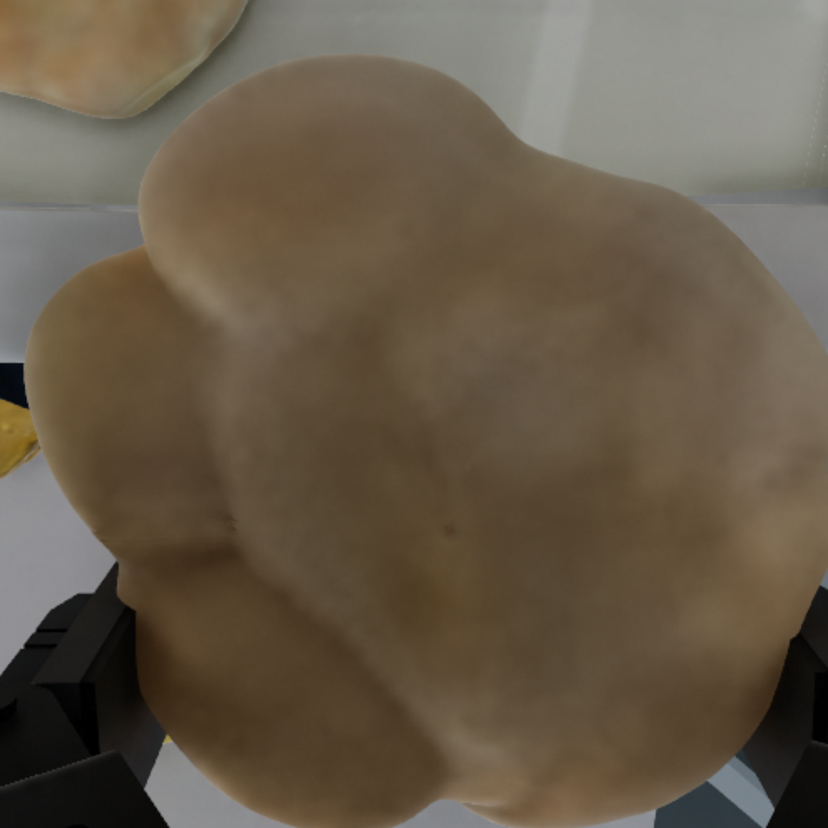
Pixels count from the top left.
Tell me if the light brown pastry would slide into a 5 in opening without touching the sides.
Yep
